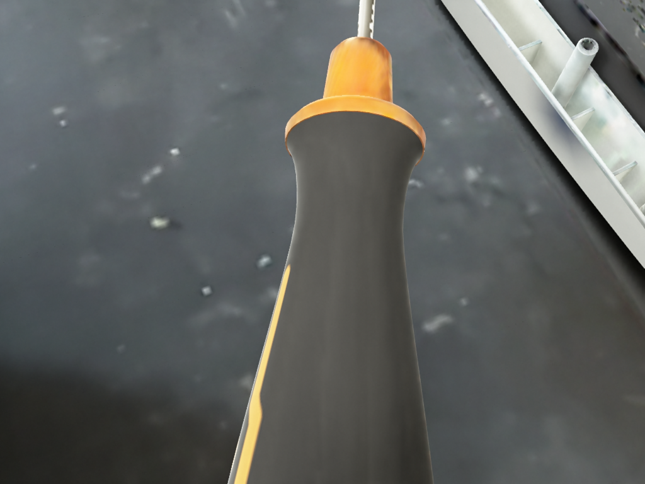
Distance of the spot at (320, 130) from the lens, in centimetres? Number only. 11.2
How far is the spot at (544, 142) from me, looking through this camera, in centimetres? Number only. 25.8
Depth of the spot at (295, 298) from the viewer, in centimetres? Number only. 10.2
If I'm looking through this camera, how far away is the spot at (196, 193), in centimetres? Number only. 24.5
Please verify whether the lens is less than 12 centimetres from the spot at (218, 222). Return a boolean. false
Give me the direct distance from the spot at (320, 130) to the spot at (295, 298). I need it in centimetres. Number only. 2.9
